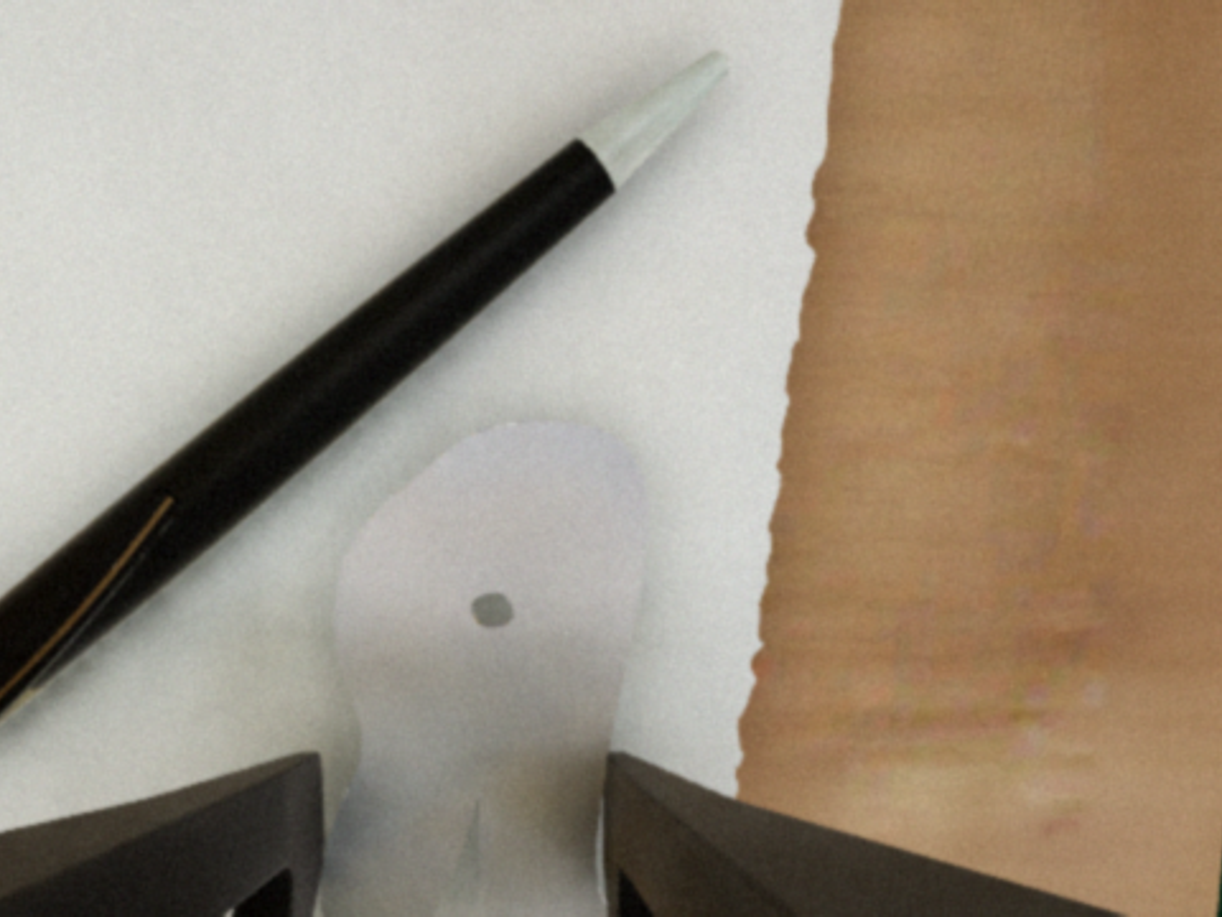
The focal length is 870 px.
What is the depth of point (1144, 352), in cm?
14.1
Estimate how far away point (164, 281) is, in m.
0.112
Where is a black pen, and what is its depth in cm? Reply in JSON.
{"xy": [77, 622], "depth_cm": 10.4}
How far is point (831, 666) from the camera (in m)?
0.149
